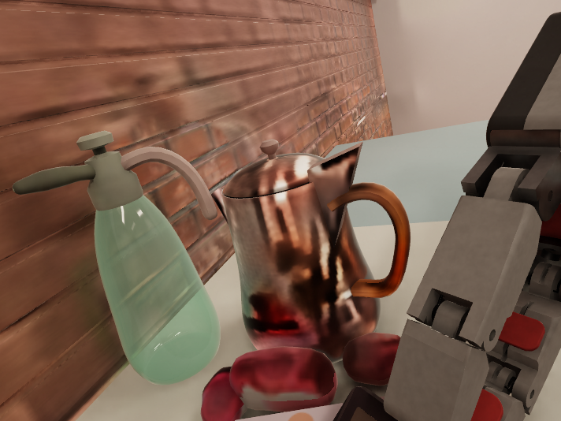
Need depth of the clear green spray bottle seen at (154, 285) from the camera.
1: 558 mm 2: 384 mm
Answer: 2
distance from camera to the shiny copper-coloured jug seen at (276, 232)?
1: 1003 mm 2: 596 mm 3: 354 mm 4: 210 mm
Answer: 3
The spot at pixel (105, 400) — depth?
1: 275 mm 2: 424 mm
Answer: 2
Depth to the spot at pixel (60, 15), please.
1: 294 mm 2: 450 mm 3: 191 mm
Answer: 2
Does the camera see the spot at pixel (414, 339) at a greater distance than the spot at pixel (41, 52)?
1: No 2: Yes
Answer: 1
